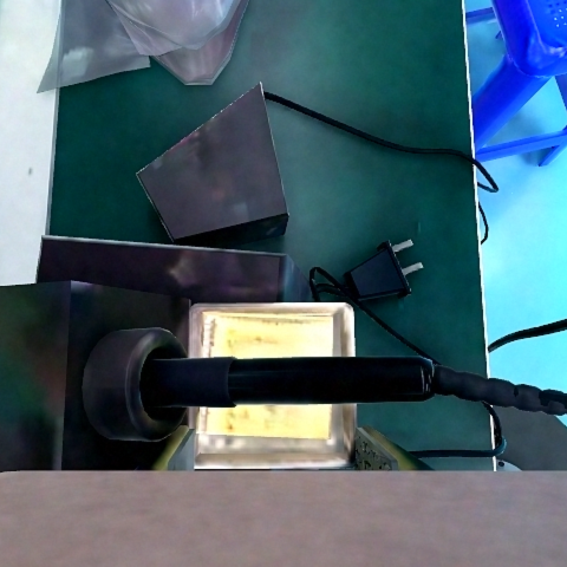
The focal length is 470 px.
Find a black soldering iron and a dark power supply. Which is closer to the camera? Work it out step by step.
Black soldering iron: at (170, 388), depth ~ 15.3 cm
Dark power supply: at (207, 201), depth ~ 28.0 cm
Compare the depths: 15.3 < 28.0
Closer: black soldering iron
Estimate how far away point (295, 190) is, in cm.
33.2
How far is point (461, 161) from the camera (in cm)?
33.5
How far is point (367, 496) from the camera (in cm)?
7.4
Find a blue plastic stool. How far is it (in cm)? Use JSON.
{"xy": [542, 34], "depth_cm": 70.9}
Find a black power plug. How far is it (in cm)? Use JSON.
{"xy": [372, 282], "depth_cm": 30.2}
